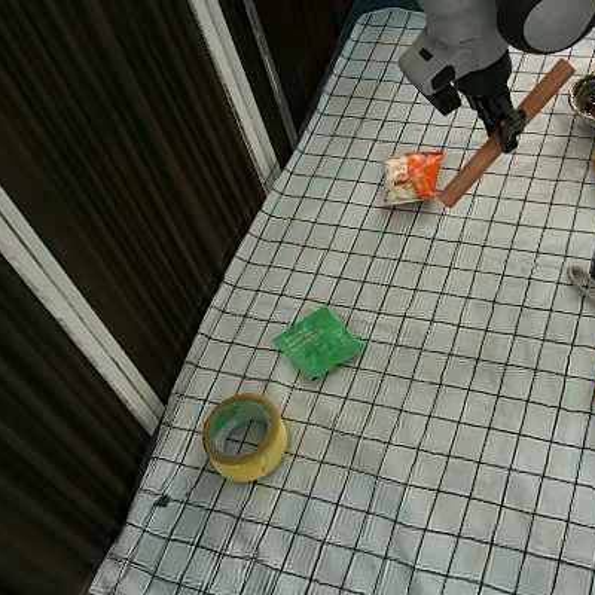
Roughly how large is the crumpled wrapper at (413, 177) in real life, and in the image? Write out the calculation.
True size ≈ 8.0 cm
Edge pixels: (385, 179), (437, 176)
Size in the image = √((437 - 385)² + (179 - 176)²) = 52 px
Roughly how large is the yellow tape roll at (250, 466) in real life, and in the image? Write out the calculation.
True size ≈ 10.9 cm
Edge pixels: (226, 400), (263, 475)
Size in the image = √((263 - 226)² + (475 - 400)²) = 84 px
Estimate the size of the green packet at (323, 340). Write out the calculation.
True size ≈ 8.6 cm
Edge pixels: (293, 361), (345, 326)
Size in the image = √((345 - 293)² + (361 - 326)²) = 63 px
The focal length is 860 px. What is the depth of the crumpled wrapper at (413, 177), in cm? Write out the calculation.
Depth = focal length · true size / size in the image = 860 · 8.0 / 52 = 132.3 cm
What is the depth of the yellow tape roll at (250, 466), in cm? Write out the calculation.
Depth = focal length · true size / size in the image = 860 · 10.9 / 84 = 111.6 cm
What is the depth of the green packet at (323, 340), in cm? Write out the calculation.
Depth = focal length · true size / size in the image = 860 · 8.6 / 63 = 117.4 cm
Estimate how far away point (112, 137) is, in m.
1.095
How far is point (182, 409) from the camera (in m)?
1.162
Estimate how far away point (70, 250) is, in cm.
103.4
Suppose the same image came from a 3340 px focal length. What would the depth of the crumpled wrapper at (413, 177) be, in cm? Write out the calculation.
Depth = focal length · true size / size in the image = 3340 · 8.0 / 52 = 513.8 cm
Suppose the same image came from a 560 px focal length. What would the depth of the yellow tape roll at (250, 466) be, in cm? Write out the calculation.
Depth = focal length · true size / size in the image = 560 · 10.9 / 84 = 72.7 cm
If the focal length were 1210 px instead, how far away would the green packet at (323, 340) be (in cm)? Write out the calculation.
Depth = focal length · true size / size in the image = 1210 · 8.6 / 63 = 165.2 cm
